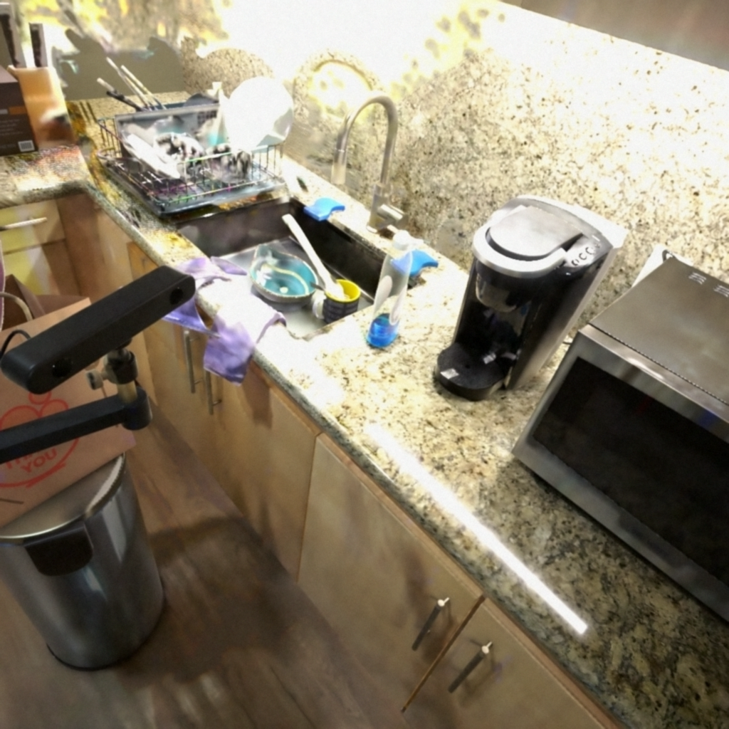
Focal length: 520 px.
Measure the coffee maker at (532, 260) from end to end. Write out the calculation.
Physical size: about 29.3 cm
Opposite edges: (483, 350), (561, 209)
Apparent size = sqrt((561 - 483)^2 + (350 - 209)^2) = 161 px
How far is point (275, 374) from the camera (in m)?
0.956
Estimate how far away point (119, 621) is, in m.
1.200
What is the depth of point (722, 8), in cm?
53.7
